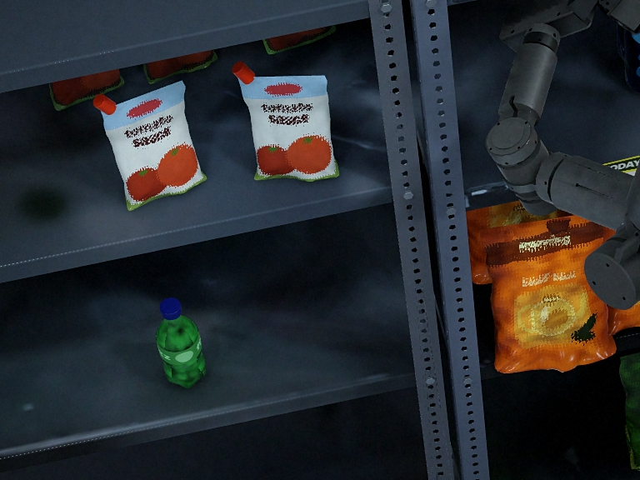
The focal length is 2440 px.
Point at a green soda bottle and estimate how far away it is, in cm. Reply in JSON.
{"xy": [177, 342], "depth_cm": 333.3}
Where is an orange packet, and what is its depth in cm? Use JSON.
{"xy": [538, 299], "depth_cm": 332.6}
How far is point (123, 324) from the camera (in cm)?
350.0
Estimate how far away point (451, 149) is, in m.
3.020
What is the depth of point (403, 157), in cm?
303.3
